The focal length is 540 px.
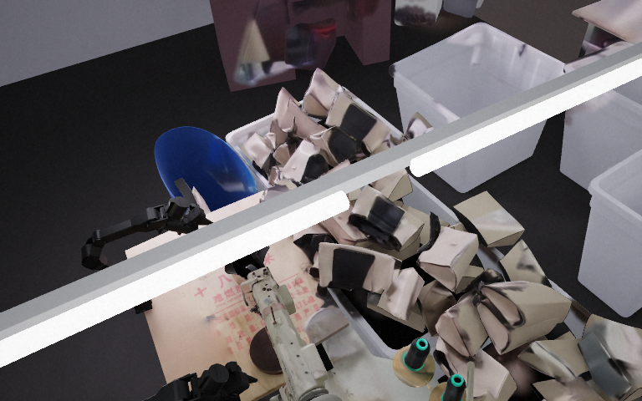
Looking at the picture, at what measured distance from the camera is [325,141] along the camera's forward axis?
2.525 meters

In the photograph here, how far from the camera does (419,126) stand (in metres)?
2.836

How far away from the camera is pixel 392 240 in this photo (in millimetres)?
2100

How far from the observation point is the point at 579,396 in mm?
1656

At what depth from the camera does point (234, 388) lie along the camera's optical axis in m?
1.448

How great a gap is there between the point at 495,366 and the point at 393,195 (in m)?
0.890

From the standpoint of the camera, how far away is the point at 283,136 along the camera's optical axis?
2686 mm

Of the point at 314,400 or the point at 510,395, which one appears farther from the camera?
the point at 510,395

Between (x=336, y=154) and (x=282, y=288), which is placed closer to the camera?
(x=282, y=288)

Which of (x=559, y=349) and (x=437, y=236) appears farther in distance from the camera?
(x=437, y=236)

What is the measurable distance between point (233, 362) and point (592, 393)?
3.578 feet

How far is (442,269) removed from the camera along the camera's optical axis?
190.7cm

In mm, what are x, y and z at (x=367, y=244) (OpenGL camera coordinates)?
(186, -175, -2164)

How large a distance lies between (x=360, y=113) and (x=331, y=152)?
9.06 inches

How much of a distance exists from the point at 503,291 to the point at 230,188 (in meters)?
1.849

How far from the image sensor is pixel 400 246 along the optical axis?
208.1cm

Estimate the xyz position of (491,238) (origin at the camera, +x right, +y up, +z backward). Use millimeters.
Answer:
(659, -147, -2086)

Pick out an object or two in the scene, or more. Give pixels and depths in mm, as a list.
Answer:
- beige sewing machine (304, 379): 1476 mm
- beige boxy pouch (366, 212): 2168 mm
